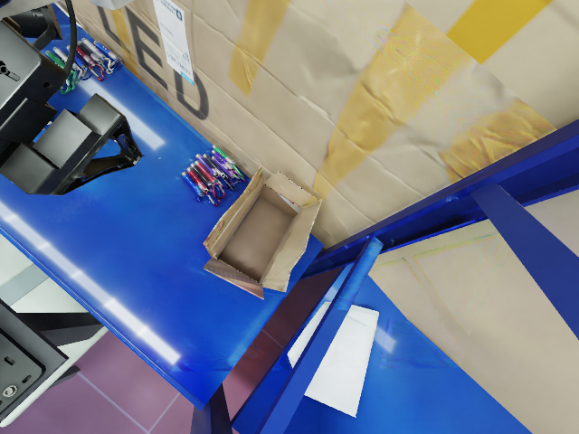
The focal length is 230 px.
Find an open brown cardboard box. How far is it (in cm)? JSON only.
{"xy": [270, 242], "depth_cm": 53.1}
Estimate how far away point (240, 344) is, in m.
0.443
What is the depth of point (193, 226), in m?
0.494
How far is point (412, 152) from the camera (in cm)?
30.9
